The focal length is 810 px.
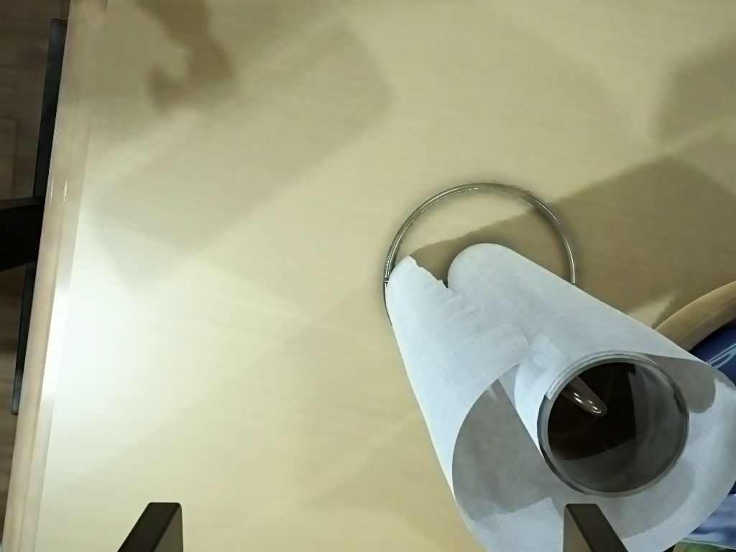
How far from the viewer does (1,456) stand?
1357mm

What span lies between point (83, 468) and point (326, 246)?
224 millimetres

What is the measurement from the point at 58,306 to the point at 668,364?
0.388m

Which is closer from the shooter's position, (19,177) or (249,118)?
(249,118)

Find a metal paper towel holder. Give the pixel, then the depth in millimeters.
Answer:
(405, 226), 518 millimeters

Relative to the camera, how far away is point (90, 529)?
1.813 feet

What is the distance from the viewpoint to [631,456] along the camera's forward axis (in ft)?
0.877

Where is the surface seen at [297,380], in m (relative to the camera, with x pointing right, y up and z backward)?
(-0.047, -0.069, -0.537)

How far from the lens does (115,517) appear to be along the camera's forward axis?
551 millimetres

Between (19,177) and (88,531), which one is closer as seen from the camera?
(88,531)

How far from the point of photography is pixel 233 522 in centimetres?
55.1

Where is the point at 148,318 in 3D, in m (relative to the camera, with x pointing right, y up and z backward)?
(-0.144, -0.028, -0.532)

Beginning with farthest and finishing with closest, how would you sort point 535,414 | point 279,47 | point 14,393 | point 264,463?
point 14,393 > point 264,463 > point 279,47 > point 535,414

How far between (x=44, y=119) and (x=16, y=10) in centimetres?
20.8

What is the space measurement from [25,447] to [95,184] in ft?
0.608

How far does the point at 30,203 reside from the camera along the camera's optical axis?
108.4cm

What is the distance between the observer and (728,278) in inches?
20.71

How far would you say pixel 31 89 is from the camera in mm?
1277
